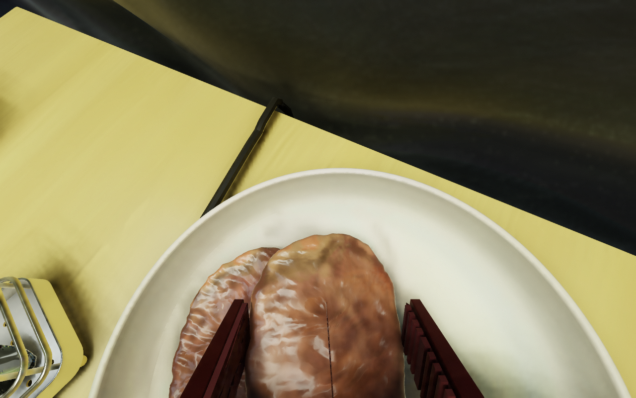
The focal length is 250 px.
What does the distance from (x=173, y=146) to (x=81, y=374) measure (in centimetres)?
15.4

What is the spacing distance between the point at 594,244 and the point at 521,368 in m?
0.08

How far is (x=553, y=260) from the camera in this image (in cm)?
13.7

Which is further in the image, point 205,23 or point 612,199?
point 612,199

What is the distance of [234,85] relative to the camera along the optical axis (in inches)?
10.66

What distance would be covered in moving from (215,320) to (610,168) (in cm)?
30.4

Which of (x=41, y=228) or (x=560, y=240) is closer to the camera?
(x=560, y=240)

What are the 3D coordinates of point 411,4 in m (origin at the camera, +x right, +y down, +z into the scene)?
(0.033, -0.069, 0.089)

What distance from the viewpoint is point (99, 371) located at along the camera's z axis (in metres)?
0.11

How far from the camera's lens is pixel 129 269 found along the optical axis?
164 millimetres

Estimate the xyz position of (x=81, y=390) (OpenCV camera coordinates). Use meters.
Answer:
(-0.132, 0.106, 0.140)

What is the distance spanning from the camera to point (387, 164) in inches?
6.76

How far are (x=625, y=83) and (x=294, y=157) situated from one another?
16.0 centimetres

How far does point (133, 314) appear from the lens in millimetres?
123

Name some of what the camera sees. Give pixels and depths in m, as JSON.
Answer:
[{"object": "black power cord", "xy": [266, 117], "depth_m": 0.184}]

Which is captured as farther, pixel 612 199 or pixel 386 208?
pixel 612 199

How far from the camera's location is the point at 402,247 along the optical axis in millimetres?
145

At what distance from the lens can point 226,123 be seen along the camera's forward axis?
203 mm
